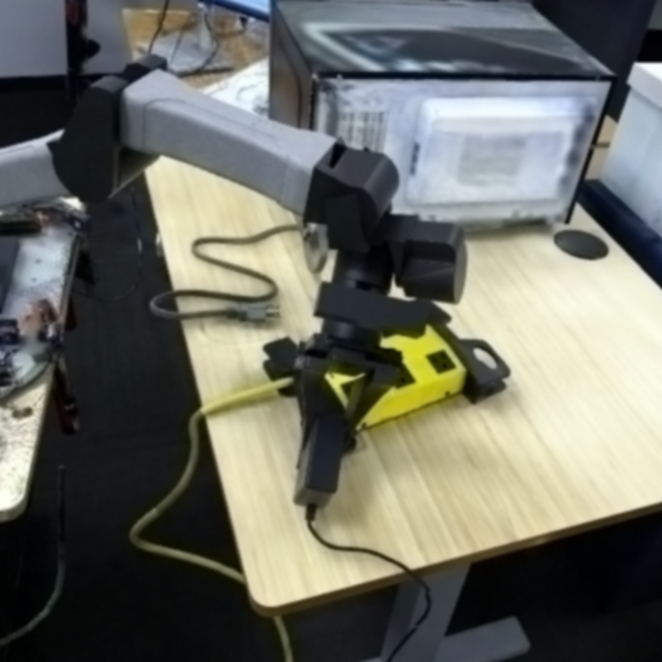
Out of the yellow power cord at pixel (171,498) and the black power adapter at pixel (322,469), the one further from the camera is the yellow power cord.
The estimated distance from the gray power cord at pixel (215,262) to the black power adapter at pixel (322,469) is 43 cm.
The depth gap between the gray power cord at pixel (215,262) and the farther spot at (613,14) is 82 cm.
